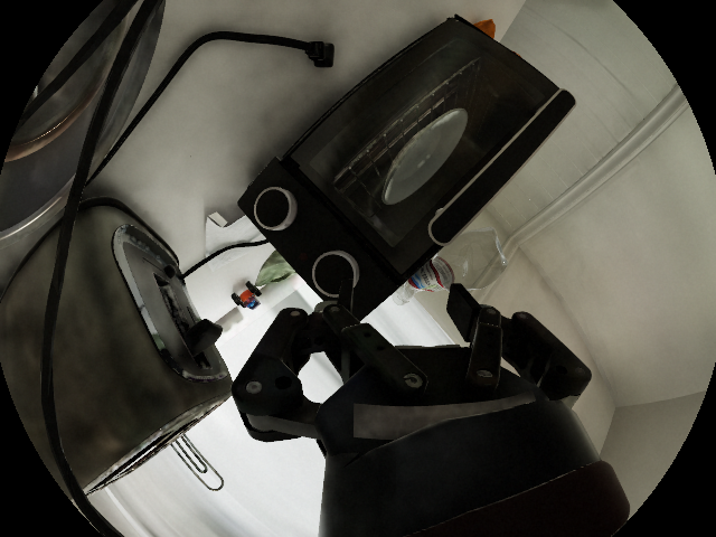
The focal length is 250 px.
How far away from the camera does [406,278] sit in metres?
0.240

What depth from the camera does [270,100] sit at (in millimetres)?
193

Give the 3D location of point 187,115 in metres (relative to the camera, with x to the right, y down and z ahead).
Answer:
(-0.135, -0.120, 0.144)

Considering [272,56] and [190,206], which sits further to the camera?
[190,206]

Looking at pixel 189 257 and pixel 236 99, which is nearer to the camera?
pixel 236 99

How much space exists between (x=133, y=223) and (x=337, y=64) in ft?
0.796

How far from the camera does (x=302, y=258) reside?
0.249 m

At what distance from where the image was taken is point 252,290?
478mm

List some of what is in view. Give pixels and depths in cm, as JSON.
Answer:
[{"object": "toy car", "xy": [250, 302], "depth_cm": 46.0}, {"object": "power cord", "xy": [324, 55], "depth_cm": 15.8}, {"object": "black toaster oven", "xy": [440, 129], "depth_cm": 20.4}, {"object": "paper napkin", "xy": [250, 233], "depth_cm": 35.7}]

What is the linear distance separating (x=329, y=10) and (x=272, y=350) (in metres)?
0.255

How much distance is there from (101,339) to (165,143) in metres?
0.153

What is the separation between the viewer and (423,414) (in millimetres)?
62

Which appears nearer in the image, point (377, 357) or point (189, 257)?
point (377, 357)

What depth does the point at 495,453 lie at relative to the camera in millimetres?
29

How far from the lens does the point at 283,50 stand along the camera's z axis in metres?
0.153

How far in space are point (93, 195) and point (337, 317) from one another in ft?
0.709

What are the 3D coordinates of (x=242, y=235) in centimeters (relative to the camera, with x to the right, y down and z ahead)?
(-16.9, -4.8, 34.5)

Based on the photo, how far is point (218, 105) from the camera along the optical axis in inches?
6.25
